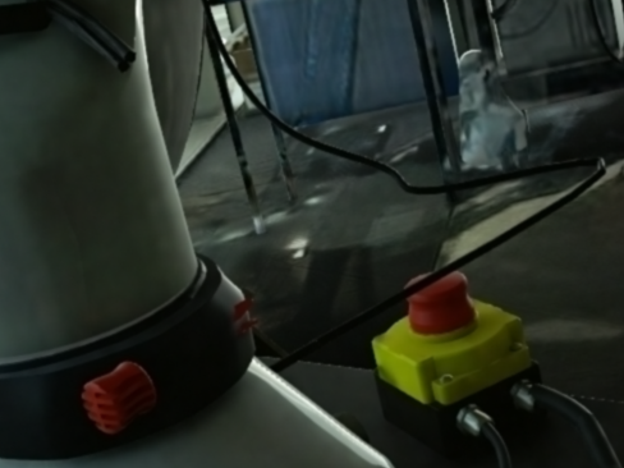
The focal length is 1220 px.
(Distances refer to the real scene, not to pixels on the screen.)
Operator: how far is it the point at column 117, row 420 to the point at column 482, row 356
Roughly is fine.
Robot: About 12 inches.
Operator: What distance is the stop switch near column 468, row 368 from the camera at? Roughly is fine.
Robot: About 26 inches.
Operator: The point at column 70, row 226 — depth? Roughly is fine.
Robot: About 17 inches.
